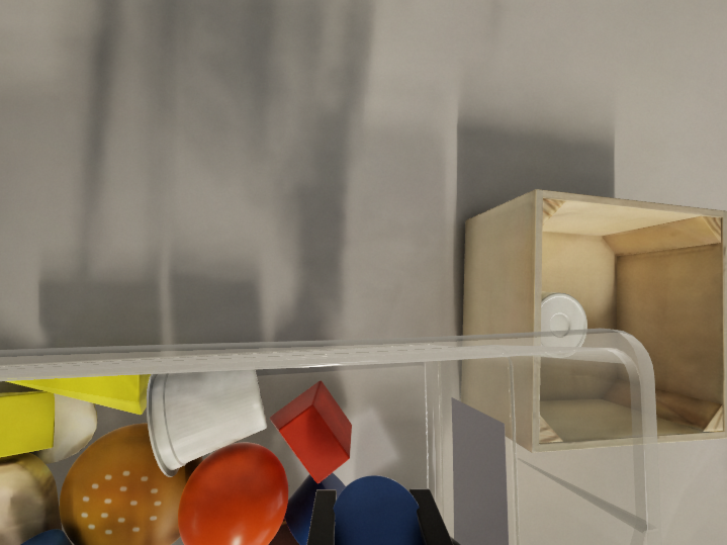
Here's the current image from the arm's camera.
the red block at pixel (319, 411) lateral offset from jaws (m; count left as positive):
+0.024
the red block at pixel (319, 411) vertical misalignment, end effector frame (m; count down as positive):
-0.017
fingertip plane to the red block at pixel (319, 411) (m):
0.051
